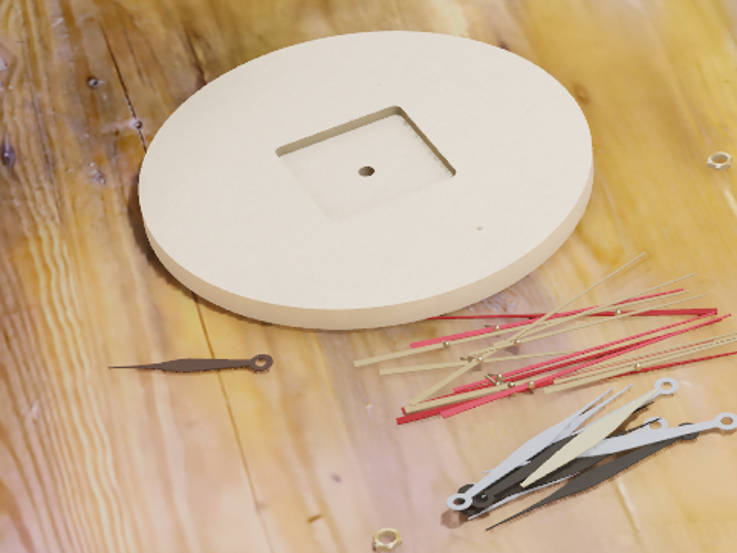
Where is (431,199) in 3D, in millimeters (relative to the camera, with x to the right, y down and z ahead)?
(28, -35, 1291)

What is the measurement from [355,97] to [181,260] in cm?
13.6

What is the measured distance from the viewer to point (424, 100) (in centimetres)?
135.0

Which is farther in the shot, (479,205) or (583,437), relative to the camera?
(479,205)

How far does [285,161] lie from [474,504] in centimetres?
25.0

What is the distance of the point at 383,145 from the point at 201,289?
0.401ft

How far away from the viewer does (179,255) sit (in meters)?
1.28

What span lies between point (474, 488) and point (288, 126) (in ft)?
0.85

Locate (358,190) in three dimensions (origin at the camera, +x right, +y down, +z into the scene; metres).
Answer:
(-0.004, -0.039, 1.311)

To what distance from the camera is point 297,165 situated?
1.33 meters

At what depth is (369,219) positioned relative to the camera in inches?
50.57

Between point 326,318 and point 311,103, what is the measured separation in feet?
0.50

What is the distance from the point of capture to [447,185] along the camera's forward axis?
4.257ft

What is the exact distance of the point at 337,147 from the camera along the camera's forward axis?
1337 mm

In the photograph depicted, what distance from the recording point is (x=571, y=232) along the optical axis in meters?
1.28

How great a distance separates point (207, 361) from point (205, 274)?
47 millimetres

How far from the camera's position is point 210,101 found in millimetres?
1367

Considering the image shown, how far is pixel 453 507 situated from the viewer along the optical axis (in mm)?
1143

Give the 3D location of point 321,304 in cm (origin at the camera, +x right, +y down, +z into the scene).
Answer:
(-2.0, 1.2, 124.2)
